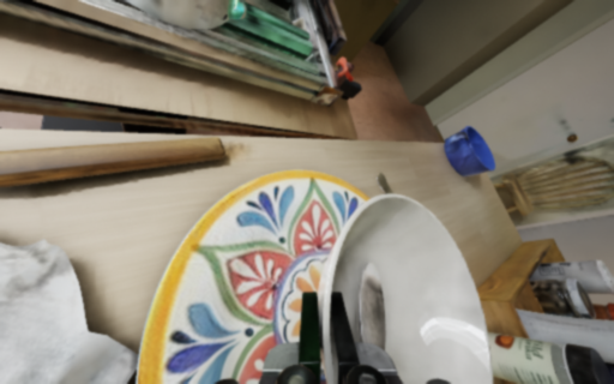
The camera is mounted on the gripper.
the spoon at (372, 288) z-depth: 16 cm
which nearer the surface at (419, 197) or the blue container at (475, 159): the surface at (419, 197)
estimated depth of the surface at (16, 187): 13 cm
